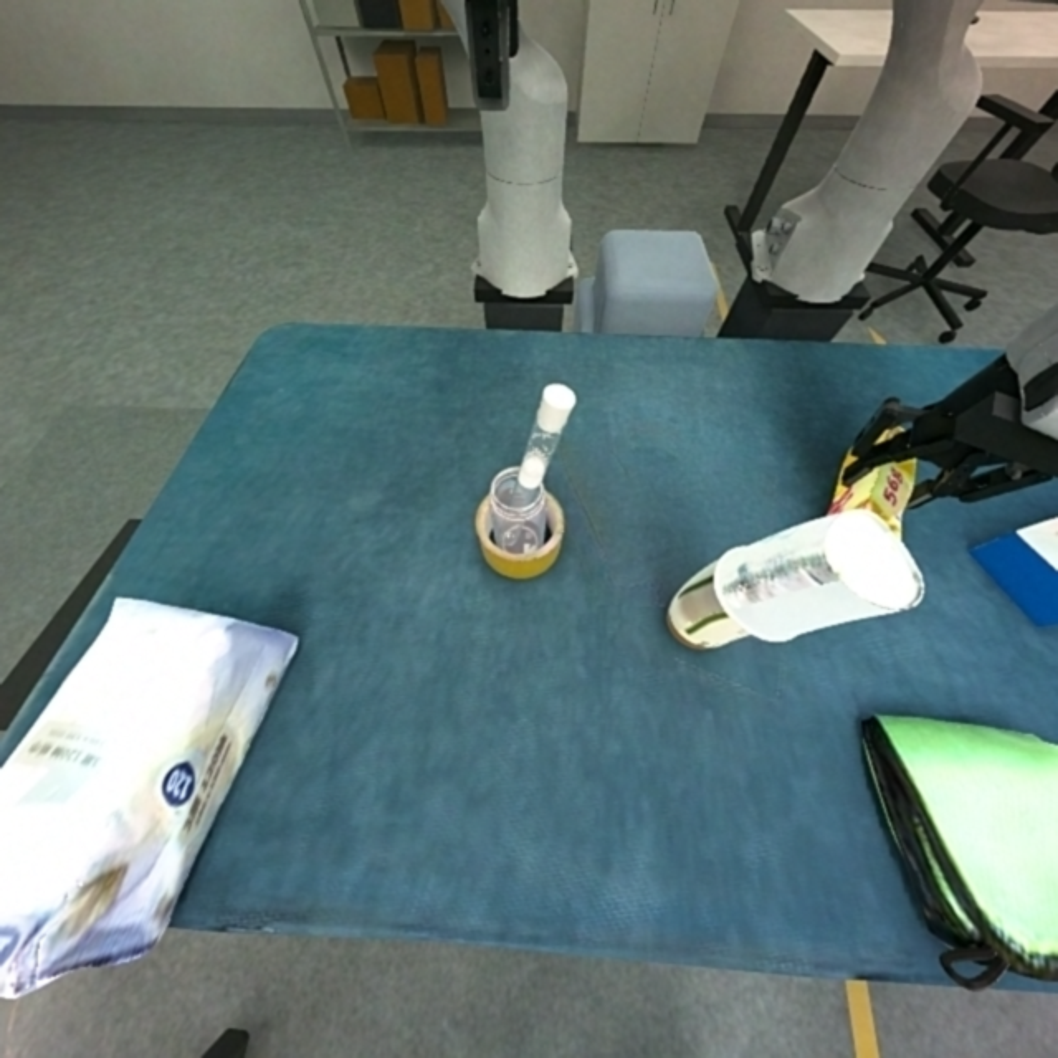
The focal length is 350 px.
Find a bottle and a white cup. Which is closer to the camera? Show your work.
Bottle: at (686, 624), depth ≈ 31.9 cm
White cup: at (774, 582), depth ≈ 21.4 cm
Comparison: 21.4 < 31.9
Closer: white cup
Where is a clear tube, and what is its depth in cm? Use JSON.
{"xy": [536, 462], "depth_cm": 26.3}
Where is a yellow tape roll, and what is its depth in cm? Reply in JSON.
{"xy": [538, 559], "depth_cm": 35.3}
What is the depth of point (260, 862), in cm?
28.7
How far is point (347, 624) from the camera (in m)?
0.372
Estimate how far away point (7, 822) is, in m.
0.221
